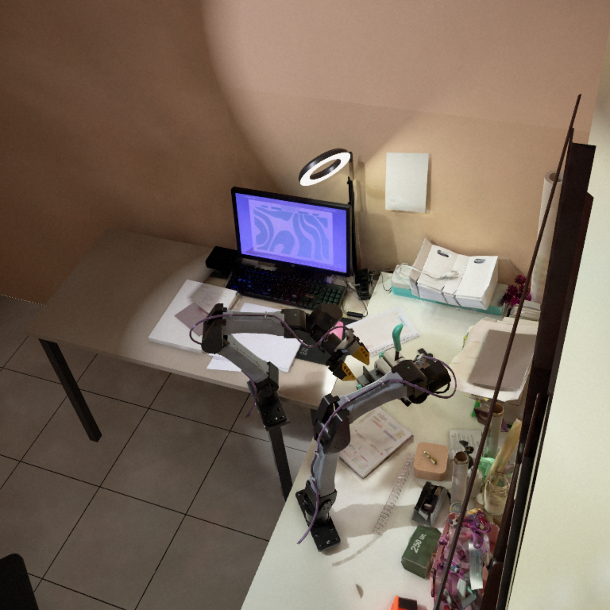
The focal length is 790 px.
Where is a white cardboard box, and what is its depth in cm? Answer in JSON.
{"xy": [476, 287], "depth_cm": 267.6}
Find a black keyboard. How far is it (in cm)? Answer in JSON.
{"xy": [267, 287], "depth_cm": 295.2}
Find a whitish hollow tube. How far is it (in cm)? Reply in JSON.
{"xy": [460, 495], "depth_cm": 221.3}
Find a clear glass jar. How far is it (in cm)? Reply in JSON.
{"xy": [496, 507], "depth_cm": 222.1}
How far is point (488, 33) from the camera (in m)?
2.200
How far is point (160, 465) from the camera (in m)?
3.367
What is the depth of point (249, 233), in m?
2.917
